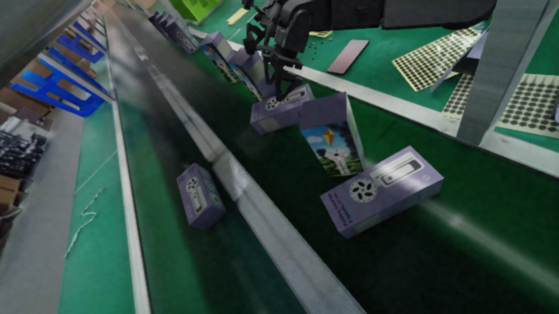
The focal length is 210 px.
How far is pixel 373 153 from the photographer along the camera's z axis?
0.488m

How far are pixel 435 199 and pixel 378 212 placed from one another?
0.400 ft

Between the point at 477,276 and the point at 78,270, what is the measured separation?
1151 millimetres

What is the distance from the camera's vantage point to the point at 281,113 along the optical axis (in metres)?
0.608

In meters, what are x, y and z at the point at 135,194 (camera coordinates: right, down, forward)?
(-0.589, 0.152, 0.866)

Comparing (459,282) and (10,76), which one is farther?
(10,76)

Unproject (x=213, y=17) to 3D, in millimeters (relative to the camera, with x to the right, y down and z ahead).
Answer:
(-484, -1022, 1551)

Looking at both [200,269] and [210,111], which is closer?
[200,269]

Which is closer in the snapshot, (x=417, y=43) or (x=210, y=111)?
(x=417, y=43)

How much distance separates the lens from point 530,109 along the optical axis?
38.1 cm

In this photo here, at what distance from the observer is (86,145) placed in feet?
4.711

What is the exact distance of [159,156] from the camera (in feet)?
3.050

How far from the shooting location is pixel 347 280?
39.0cm

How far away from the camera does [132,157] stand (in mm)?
1048

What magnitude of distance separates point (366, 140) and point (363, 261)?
0.267 m

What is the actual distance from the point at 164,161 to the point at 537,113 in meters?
1.074

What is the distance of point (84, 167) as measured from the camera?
4.102ft
